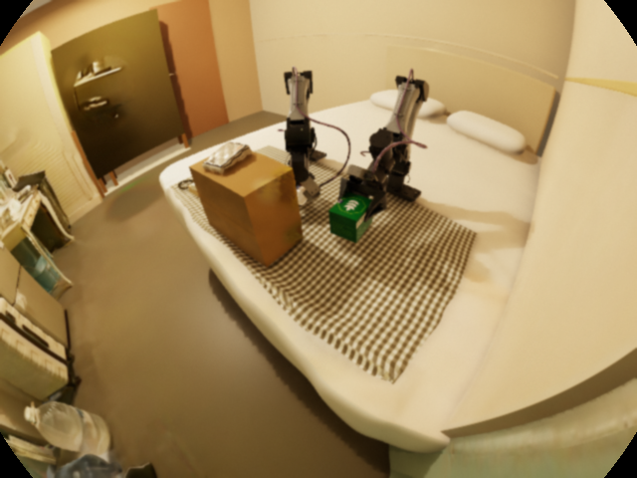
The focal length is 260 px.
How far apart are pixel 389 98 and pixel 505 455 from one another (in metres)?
2.07

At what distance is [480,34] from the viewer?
1.21 metres

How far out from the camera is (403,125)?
65.7cm

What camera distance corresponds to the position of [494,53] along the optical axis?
1.22 m

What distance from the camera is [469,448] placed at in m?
0.26

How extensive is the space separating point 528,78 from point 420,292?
71.63 inches

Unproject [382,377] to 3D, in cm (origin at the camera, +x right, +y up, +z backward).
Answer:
(12.4, -26.8, -43.6)

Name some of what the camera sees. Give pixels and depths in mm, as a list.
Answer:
- white wipes pack (225, 152): 630 mm
- brown cardboard box (265, 231): 627 mm
- green box (348, 220): 597 mm

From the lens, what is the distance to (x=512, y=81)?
122.2cm

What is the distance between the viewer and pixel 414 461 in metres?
0.47

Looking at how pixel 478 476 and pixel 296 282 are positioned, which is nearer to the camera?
pixel 478 476

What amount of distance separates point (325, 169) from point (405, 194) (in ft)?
1.21

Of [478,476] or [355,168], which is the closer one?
[478,476]

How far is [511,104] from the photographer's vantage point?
4.364ft

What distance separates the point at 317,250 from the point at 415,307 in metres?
0.32

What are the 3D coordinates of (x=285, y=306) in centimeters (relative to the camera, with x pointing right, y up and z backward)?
(-7.8, -15.8, -58.5)

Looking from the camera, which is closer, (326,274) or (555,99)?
(326,274)

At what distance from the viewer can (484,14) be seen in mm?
1071
